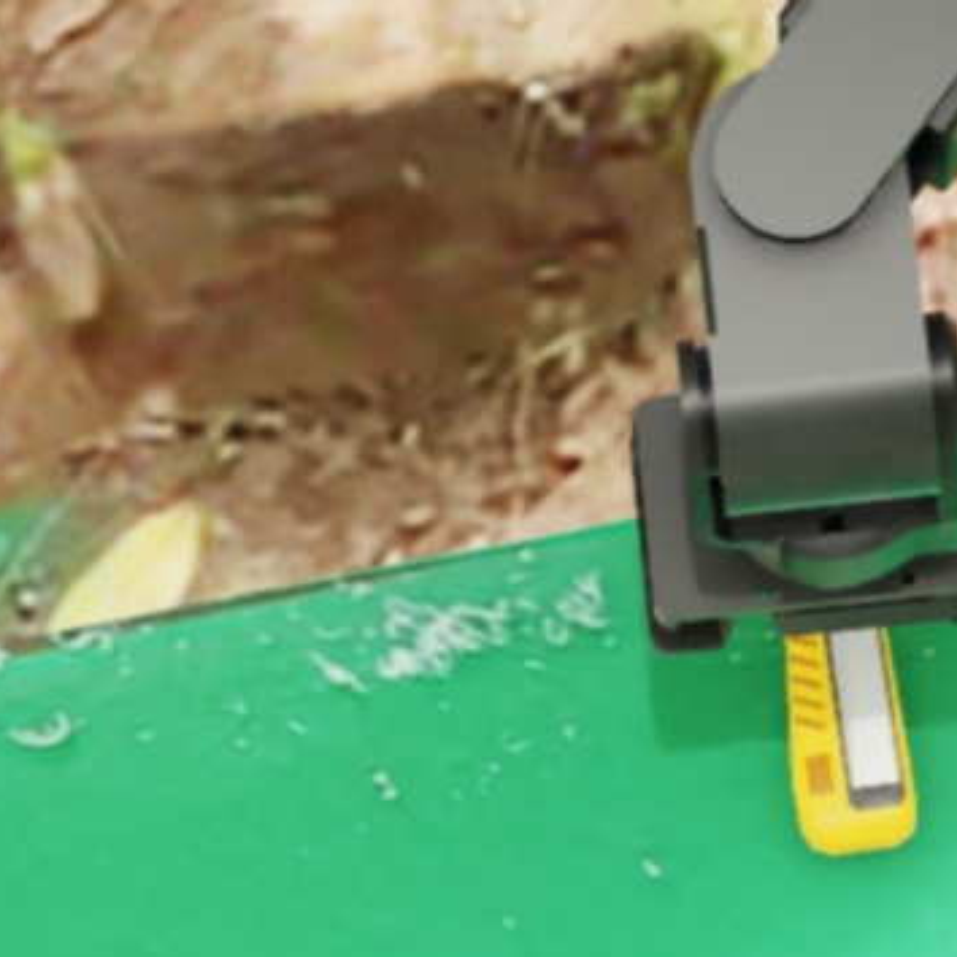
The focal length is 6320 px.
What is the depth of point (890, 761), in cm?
186.5
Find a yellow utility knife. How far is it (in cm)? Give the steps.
Position in the image: (850, 712)
Endpoints: (792, 748), (902, 731)
Apparent size = √((902 − 792)² + (748 − 731)²) = 111 px
Actual size ≈ 3.3 cm
Depth = focal length × actual size / apparent size = 6320 × 3.3 / 111 = 187.9 cm
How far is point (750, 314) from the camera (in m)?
1.67
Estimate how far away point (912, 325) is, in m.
1.66
